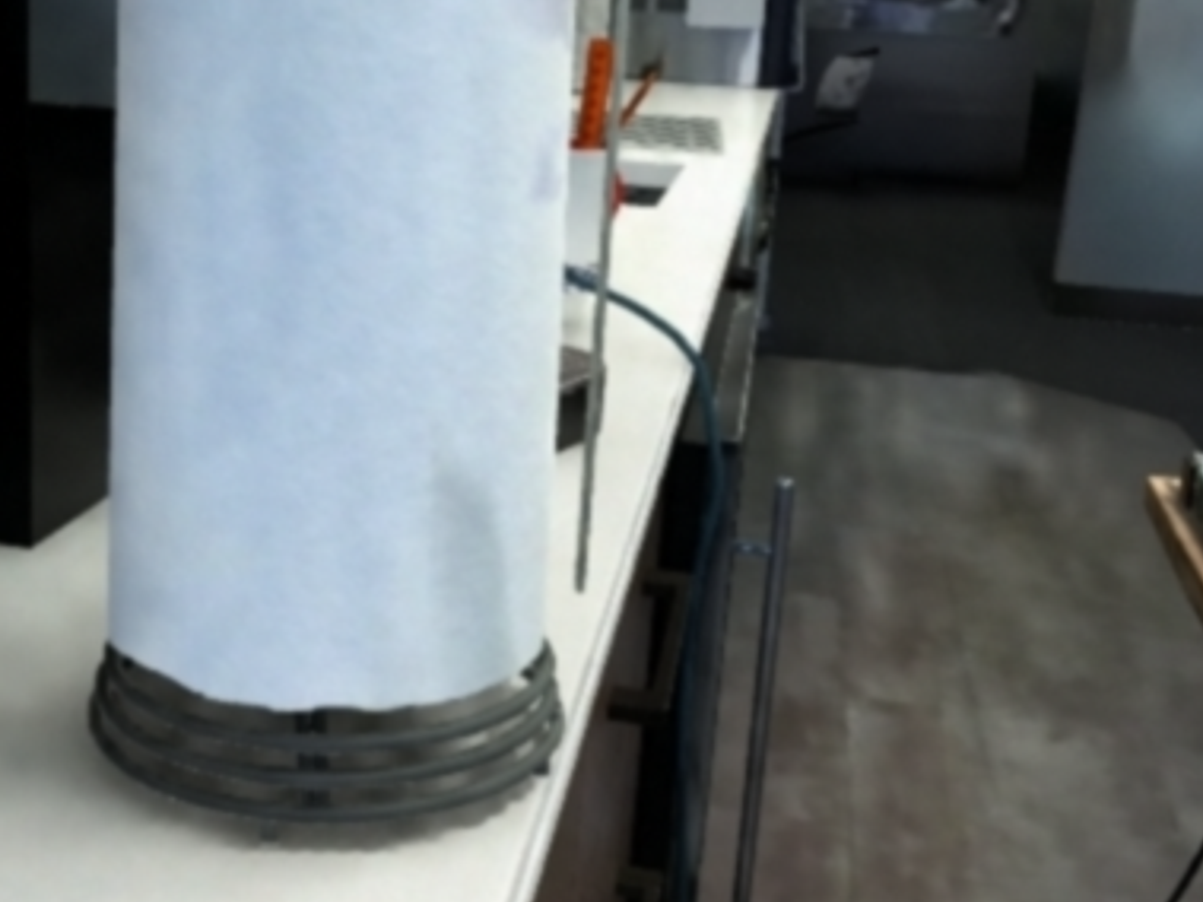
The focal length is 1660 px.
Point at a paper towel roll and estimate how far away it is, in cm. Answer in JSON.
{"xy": [255, 433], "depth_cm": 49.1}
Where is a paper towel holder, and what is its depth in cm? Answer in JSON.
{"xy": [109, 671], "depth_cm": 55.1}
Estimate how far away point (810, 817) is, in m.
2.33
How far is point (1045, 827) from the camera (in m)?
2.33
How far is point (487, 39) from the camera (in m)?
0.48
